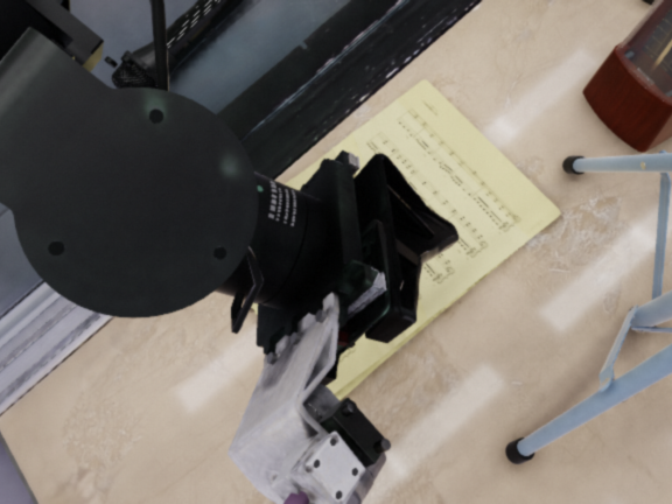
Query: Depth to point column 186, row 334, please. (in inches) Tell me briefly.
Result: Depth: 21 inches.
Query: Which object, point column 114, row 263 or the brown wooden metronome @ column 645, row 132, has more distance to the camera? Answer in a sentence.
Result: That's the brown wooden metronome @ column 645, row 132.
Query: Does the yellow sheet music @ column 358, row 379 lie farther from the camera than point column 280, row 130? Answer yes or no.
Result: no
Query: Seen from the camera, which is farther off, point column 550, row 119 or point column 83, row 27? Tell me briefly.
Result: Farther: point column 550, row 119
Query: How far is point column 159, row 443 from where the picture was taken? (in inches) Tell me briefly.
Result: 20 inches from the camera.
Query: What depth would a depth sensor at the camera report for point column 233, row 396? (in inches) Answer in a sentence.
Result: I'd estimate 20 inches.
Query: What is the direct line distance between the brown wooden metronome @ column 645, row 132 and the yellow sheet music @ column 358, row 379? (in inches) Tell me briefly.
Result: 14 inches or so.
